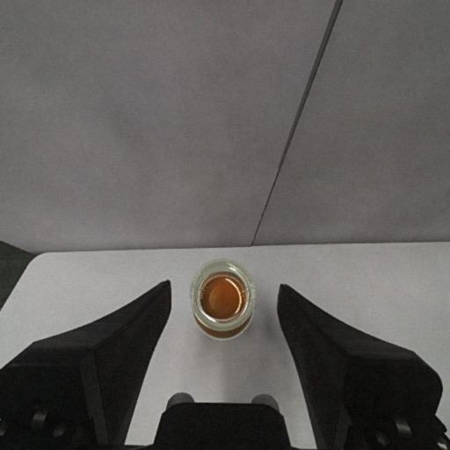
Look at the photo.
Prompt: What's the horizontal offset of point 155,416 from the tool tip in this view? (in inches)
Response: 3.2 inches to the left

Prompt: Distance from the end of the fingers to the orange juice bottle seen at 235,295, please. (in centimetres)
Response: roughly 1.5 centimetres

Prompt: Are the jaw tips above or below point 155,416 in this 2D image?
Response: above

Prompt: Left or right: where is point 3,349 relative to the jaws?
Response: left

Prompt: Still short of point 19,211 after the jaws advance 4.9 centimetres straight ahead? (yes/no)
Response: yes

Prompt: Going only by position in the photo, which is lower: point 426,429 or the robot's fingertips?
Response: point 426,429

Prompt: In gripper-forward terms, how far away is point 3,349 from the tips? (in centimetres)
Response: roughly 8.2 centimetres

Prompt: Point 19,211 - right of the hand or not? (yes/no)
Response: no

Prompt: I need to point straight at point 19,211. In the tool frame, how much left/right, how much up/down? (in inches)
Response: 9.9 inches to the left, 1.8 inches up

